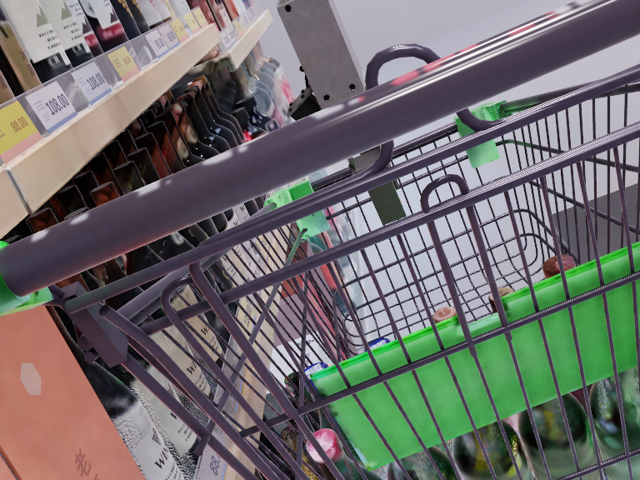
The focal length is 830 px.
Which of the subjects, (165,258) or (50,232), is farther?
(165,258)

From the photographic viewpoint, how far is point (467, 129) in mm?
1167

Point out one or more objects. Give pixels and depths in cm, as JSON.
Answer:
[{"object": "grey wire shopping cart", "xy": [547, 331], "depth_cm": 63.0}]

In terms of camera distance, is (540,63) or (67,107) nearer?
(540,63)

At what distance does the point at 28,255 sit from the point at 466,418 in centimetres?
41.6

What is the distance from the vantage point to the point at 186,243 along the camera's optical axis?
43.41 inches

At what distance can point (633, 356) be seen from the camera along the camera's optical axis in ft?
2.224

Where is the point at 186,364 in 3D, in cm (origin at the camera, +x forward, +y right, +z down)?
(93.6, -15.2, 14.1)

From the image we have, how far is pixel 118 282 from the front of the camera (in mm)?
490

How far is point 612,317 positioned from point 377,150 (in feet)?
0.766

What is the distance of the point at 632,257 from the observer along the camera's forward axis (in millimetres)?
584

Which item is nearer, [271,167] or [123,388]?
[271,167]

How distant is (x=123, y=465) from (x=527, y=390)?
34.0cm

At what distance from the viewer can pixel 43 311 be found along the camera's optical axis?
653 mm

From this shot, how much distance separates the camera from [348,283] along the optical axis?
1.241 m

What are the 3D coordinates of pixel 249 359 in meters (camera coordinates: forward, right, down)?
(0.558, -0.048, 0.081)

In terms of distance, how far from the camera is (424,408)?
662 millimetres

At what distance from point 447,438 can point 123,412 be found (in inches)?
11.48
